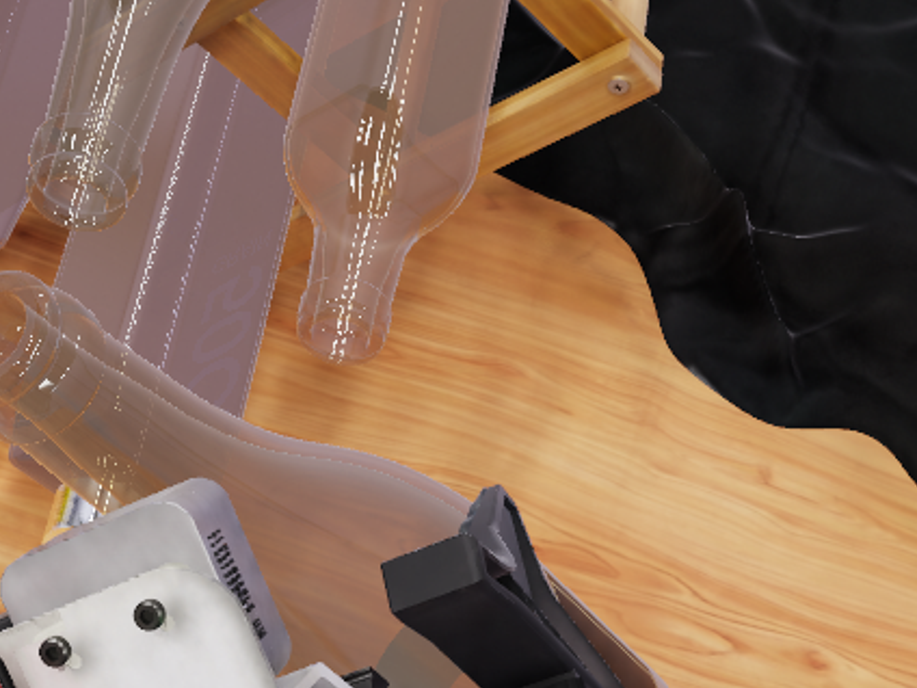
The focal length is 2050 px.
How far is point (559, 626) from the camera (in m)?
0.50
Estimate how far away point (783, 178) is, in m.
0.86
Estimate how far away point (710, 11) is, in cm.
89.3
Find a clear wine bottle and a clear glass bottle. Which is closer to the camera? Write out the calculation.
Clear wine bottle: at (98, 74), depth ≈ 58.5 cm
Clear glass bottle: at (394, 156), depth ≈ 67.2 cm
Depths: 58.5 < 67.2
Answer: clear wine bottle
